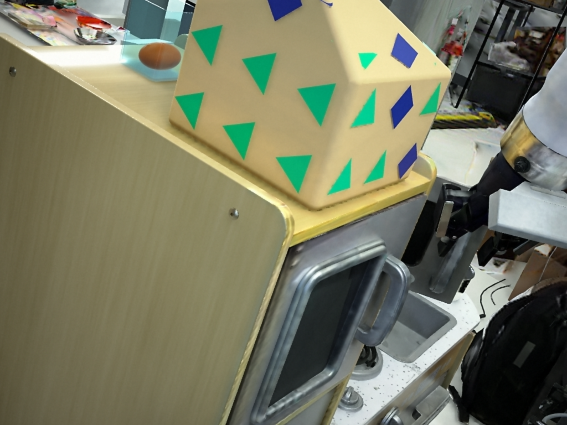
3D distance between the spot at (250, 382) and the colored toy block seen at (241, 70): 268 mm.
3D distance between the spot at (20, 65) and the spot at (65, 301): 230 mm.
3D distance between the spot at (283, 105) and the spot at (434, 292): 454 mm.
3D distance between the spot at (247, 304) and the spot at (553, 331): 1759 mm.
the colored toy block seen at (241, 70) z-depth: 615 mm.
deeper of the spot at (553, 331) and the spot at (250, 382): The spot at (553, 331).
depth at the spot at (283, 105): 596 mm.
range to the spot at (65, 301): 716 mm.
